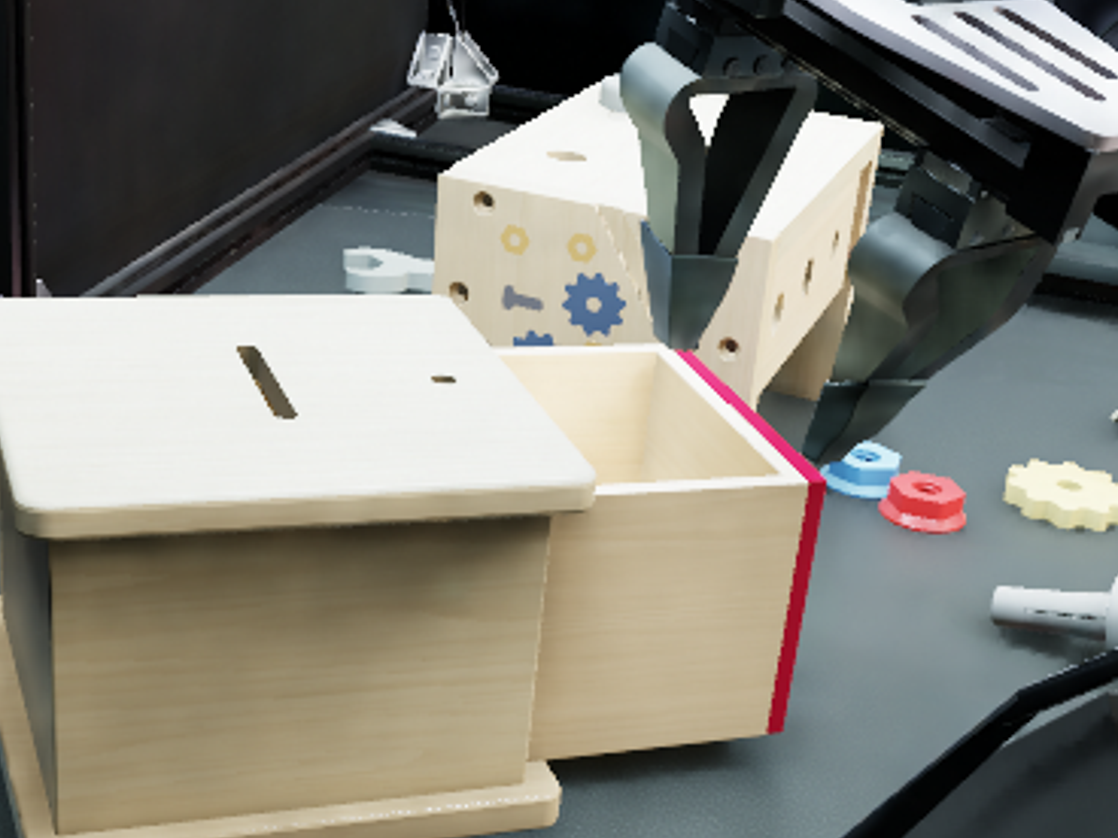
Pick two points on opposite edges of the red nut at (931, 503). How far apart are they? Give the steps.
Real size ~ 3.1 cm
Endpoints: (887, 495), (962, 510)
Size in the image = sqrt((962 - 887)**2 + (510 - 495)**2) = 76 px
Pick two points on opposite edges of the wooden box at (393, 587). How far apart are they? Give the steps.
Real size ~ 23.2 cm
Endpoints: (0, 592), (807, 583)
Size in the image = sqrt((807 - 0)**2 + (592 - 583)**2) = 807 px
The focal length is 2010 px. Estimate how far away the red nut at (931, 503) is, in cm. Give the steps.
Depth = focal length * real size / size in the image = 2010 * 3.1 / 76 = 82.0 cm
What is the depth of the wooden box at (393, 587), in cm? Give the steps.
Depth = focal length * real size / size in the image = 2010 * 23.2 / 807 = 57.8 cm
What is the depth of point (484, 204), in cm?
73.3
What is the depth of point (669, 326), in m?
0.535
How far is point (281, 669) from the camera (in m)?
0.538
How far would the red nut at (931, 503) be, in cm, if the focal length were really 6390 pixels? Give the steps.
Depth = focal length * real size / size in the image = 6390 * 3.1 / 76 = 260.6 cm
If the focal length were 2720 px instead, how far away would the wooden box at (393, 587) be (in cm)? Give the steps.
Depth = focal length * real size / size in the image = 2720 * 23.2 / 807 = 78.2 cm
